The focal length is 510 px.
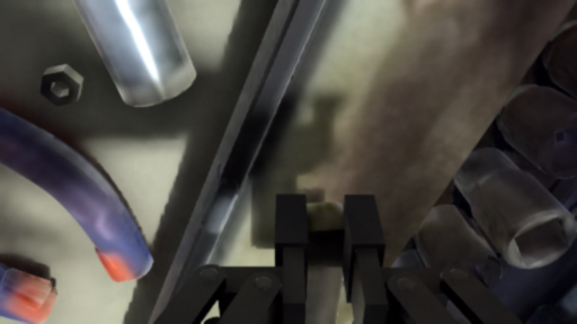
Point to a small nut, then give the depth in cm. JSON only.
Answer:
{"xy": [70, 95], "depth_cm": 14.2}

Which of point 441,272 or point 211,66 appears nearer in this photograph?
point 441,272

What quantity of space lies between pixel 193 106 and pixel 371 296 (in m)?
0.087

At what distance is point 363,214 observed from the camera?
0.112m

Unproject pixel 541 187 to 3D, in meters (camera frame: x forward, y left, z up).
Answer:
(0.150, -0.075, -0.007)

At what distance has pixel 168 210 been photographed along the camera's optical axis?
0.574ft

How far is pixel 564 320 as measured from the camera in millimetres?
208

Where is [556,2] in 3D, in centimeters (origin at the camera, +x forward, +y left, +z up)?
(13.3, -7.0, 4.2)

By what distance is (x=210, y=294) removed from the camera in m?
0.092

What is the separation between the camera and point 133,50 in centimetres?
12.1

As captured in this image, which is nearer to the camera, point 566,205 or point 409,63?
point 409,63

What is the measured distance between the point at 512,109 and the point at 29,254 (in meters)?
0.166

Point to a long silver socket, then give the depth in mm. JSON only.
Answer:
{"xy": [138, 51], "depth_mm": 122}

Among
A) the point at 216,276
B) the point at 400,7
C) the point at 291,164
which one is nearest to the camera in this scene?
the point at 216,276

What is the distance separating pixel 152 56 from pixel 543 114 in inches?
4.18

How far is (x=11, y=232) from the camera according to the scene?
0.559 ft

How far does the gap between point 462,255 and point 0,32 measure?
0.148m

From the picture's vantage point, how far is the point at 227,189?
0.138m

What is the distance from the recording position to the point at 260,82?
0.125 metres
